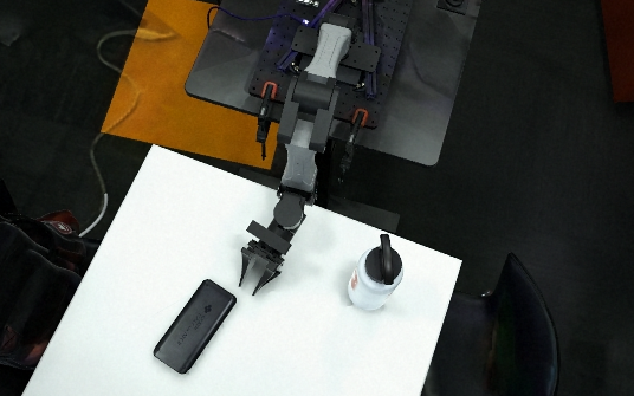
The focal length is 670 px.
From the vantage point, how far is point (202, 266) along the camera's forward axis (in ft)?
4.83

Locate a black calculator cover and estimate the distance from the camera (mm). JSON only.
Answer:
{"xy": [206, 323], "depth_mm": 1411}

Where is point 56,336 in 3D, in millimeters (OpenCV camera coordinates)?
(-543, 288, 1407)

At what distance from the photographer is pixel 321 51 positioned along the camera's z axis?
130.4 centimetres

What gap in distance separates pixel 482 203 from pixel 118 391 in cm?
141.5

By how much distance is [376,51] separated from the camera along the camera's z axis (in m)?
1.53

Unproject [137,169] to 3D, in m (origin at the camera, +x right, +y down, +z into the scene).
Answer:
(-0.617, -0.098, 2.317)

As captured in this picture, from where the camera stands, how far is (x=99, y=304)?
56.42 inches

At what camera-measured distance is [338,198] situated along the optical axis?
223.1cm

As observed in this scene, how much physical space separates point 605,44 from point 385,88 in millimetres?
1460

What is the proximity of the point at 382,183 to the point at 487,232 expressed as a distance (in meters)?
0.40

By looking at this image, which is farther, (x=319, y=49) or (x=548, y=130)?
(x=548, y=130)

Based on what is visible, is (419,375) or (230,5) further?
(230,5)

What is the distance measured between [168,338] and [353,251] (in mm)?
438

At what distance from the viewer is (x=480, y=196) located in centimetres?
233.3

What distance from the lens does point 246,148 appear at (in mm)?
2359

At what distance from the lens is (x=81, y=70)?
8.000 feet

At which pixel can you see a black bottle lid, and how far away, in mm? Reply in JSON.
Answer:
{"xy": [385, 257], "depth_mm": 1203}

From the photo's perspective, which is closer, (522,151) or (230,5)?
(230,5)
